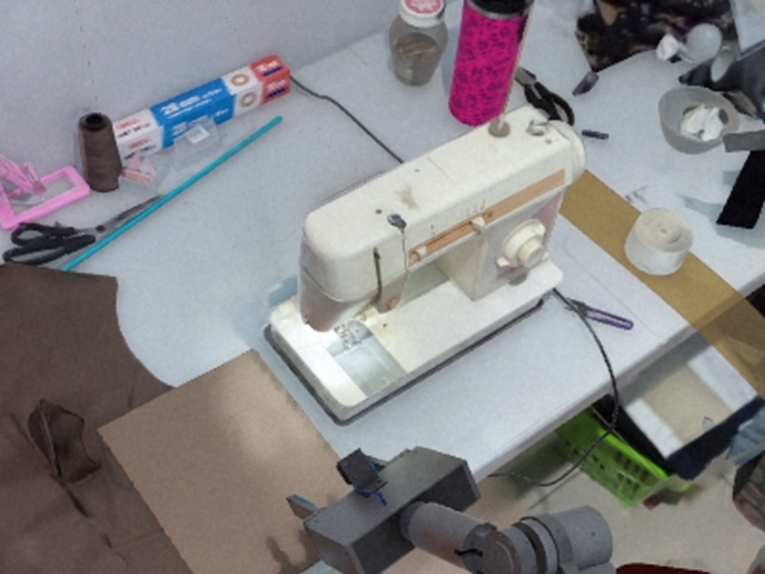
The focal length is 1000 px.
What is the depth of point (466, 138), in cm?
118.7
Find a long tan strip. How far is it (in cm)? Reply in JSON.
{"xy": [722, 309], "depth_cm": 144.0}
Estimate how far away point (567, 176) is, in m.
1.231
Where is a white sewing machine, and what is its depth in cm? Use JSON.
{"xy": [453, 256], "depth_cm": 129.9}
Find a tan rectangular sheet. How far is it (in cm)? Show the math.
Location: (243, 536)
Edge pixels: (162, 526), (313, 425)
Span in the image = sqrt((313 - 162)^2 + (526 - 425)^2) = 182 px
True span ≈ 22.6 cm
Depth = focal length * true span / span in the image = 1000 * 22.6 / 182 = 124.2 cm
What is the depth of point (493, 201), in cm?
117.1
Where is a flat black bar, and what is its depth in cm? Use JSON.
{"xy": [750, 193], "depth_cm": 155.0}
